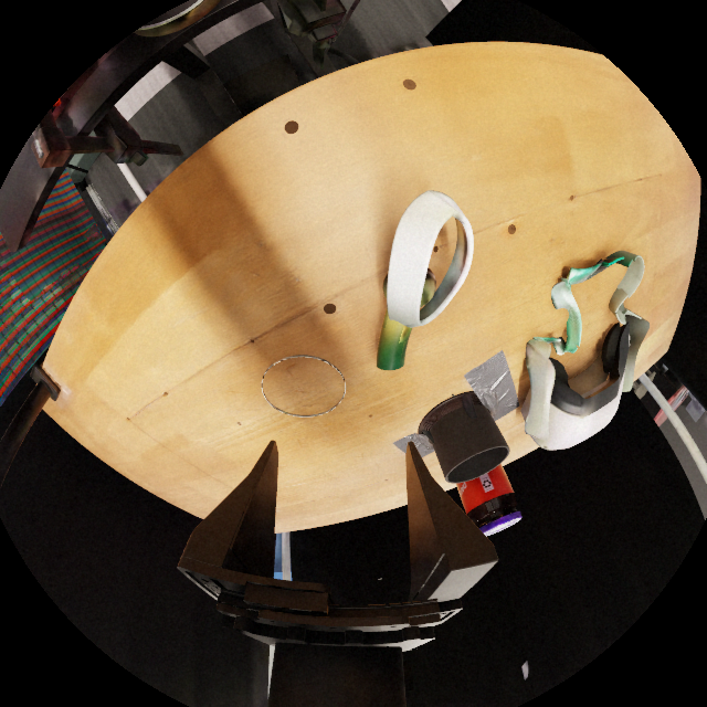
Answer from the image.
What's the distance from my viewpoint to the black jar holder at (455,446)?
Approximately 252 millimetres
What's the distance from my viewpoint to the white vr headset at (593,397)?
Approximately 219 millimetres
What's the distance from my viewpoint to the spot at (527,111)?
Approximately 109 millimetres
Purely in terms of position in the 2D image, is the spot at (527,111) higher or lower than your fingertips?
Higher
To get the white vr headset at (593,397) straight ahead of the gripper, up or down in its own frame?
Down
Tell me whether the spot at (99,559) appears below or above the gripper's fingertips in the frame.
Below
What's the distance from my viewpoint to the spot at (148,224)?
Approximately 137 millimetres
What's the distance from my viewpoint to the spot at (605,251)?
Approximately 182 millimetres
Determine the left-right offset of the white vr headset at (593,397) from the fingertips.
Right by 283 millimetres
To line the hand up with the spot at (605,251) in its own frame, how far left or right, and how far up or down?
Right by 277 millimetres, up by 136 millimetres
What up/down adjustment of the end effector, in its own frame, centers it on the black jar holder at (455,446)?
Down by 80 millimetres
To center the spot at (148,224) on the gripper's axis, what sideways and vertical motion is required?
Left by 140 millimetres, up by 138 millimetres
